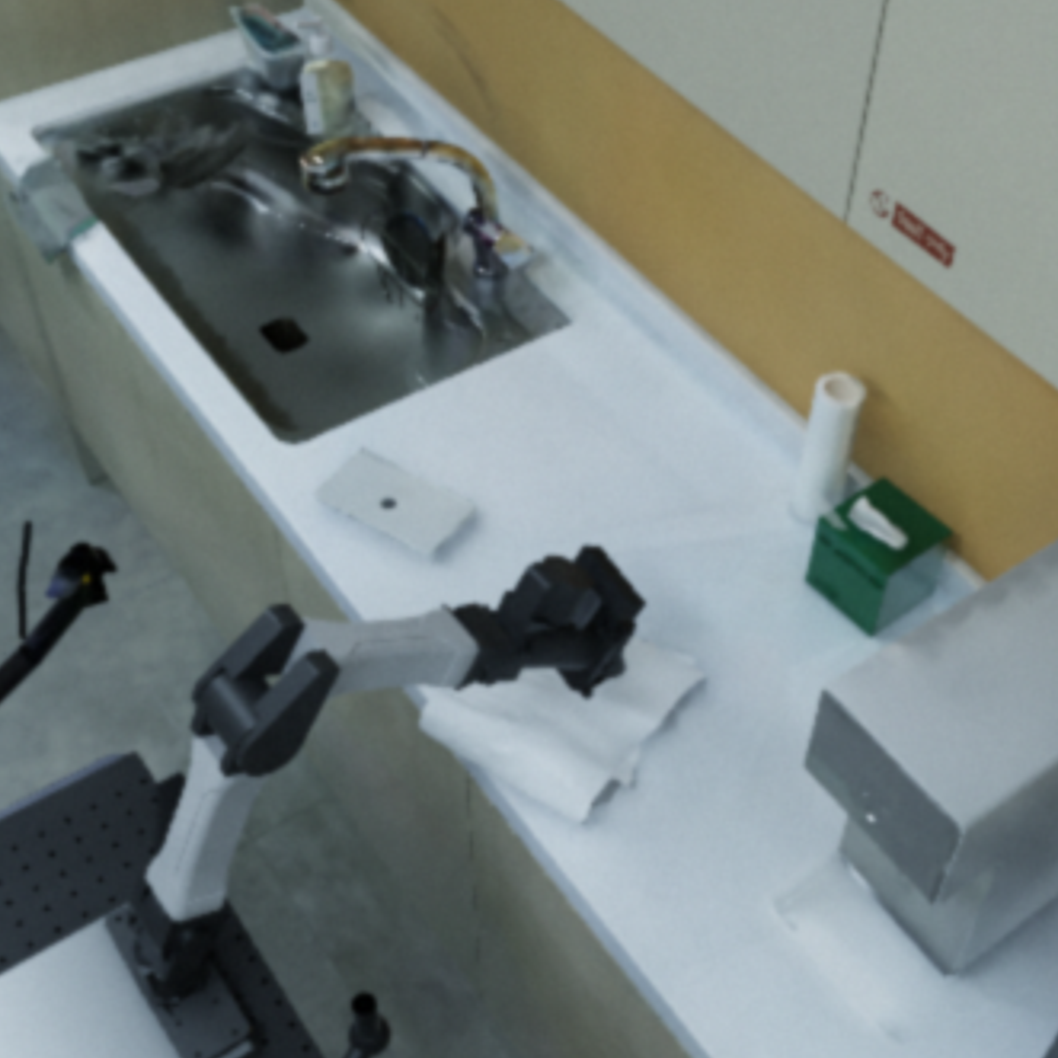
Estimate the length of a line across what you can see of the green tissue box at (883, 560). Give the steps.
Physical span ~ 19.6 cm
Edges: (808, 496), (926, 597)
Span in the image = sqrt((926 - 808)**2 + (597 - 496)**2) = 155 px
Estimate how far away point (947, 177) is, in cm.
116.0
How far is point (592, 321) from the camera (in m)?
2.207
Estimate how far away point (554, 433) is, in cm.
205.3
